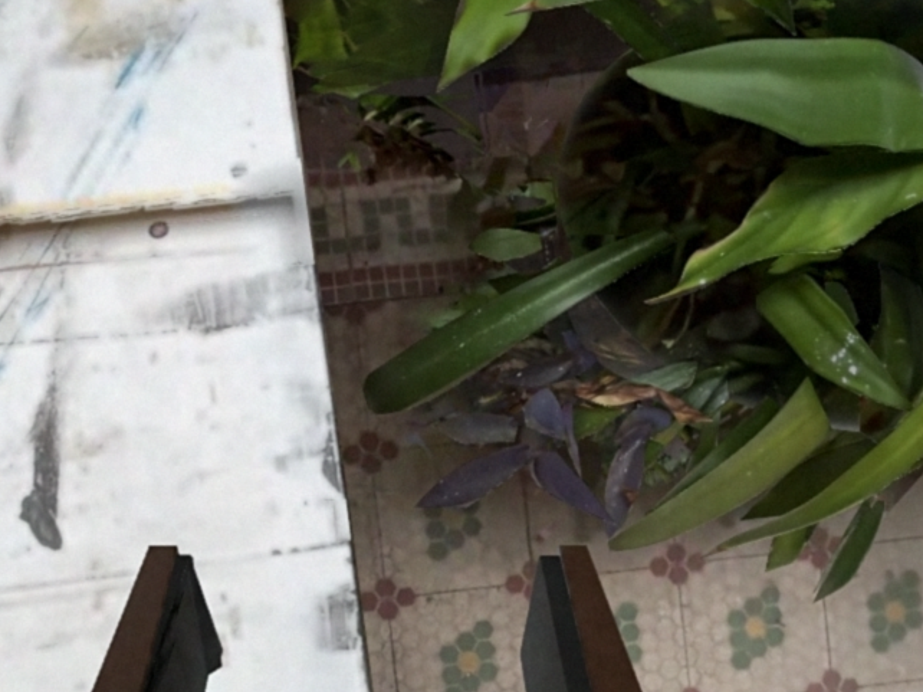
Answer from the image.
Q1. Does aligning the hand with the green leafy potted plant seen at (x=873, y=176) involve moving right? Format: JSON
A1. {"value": true}

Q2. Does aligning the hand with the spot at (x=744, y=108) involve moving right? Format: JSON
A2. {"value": true}

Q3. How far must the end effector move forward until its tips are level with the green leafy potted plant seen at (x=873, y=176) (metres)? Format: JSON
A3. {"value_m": 0.306}

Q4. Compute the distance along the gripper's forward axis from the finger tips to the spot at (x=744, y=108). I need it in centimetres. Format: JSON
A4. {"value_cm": 25.0}

